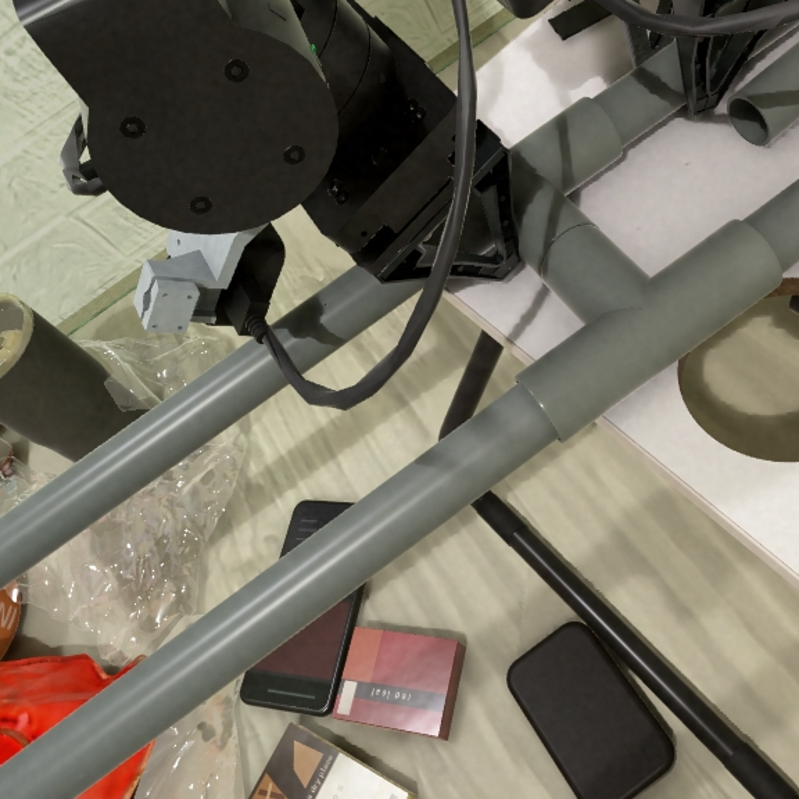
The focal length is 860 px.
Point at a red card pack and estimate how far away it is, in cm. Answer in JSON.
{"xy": [382, 667], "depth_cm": 56.1}
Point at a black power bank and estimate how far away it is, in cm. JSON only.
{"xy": [552, 684], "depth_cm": 52.5}
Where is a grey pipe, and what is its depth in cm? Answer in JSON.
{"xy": [627, 110], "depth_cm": 38.2}
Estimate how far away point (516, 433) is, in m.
0.32
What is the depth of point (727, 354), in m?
0.62
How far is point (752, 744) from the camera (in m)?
0.49
